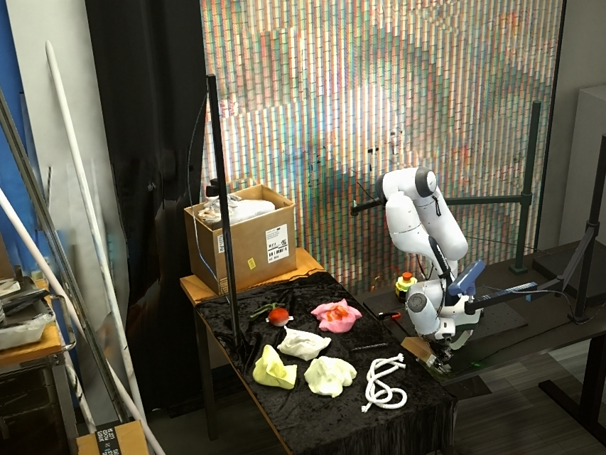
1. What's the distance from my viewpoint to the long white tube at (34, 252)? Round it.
323 centimeters
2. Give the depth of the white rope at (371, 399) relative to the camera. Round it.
260 centimeters
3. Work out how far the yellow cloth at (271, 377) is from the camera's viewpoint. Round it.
270 centimeters
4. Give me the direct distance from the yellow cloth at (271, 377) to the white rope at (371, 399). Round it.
35 centimeters
